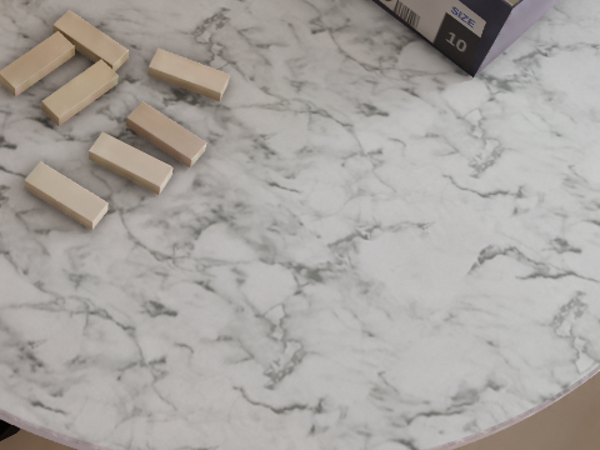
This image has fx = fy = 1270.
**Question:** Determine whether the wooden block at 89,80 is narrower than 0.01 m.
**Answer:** no

